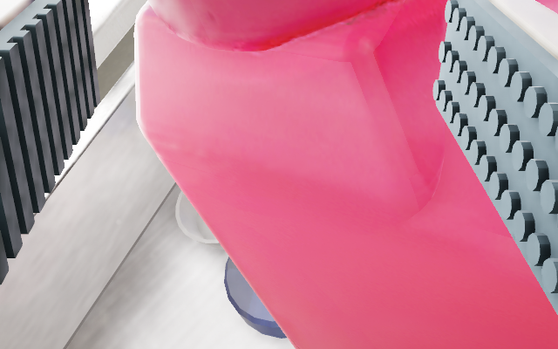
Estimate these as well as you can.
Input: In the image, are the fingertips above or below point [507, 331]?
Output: In the image, the fingertips are above point [507, 331].
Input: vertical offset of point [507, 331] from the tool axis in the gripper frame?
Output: The up/down offset of point [507, 331] from the tool axis, in gripper coordinates, is 132 mm down.
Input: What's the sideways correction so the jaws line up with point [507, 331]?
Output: That's 85 mm to the right.
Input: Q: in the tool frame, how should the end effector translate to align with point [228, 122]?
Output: 13 mm to the left and 64 mm down, roughly.
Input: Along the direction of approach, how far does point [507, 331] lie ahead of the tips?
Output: Estimated 74 mm.
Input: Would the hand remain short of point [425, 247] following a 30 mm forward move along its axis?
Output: yes
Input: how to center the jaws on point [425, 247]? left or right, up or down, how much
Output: Shift 51 mm to the right and 94 mm down.
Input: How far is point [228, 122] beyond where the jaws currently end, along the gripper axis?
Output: Point [228, 122]: 107 mm.
